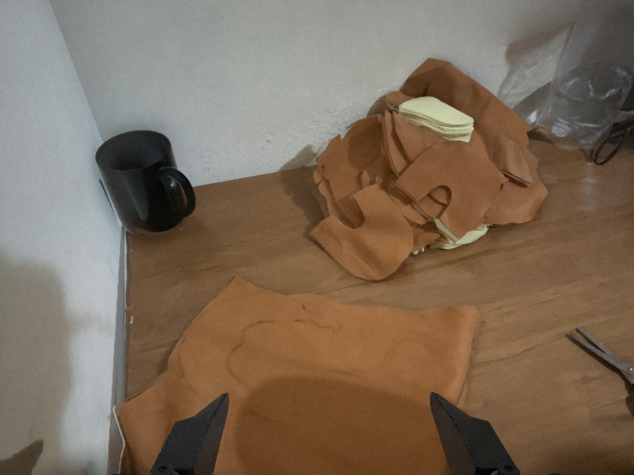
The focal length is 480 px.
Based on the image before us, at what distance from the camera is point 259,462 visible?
1.316 feet

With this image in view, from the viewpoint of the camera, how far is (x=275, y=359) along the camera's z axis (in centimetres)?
47.1

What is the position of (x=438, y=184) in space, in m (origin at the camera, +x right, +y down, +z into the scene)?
(0.143, -0.063, 0.566)

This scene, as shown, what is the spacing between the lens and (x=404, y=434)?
41.7cm

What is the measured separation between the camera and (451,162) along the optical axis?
58.8cm

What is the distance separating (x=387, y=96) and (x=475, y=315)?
32.4cm

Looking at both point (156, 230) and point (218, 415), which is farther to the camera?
point (156, 230)

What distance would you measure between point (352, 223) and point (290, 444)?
273 mm

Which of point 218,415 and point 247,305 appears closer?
point 218,415

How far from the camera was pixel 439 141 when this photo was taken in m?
0.607

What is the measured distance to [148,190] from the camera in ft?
1.795

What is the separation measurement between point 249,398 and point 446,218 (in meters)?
0.295

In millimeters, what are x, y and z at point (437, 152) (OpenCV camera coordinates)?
(148, -104, 593)

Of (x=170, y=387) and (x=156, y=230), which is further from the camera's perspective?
(x=156, y=230)

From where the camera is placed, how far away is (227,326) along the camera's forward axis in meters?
0.498

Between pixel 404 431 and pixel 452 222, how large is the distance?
0.248m

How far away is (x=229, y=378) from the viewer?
0.456 meters
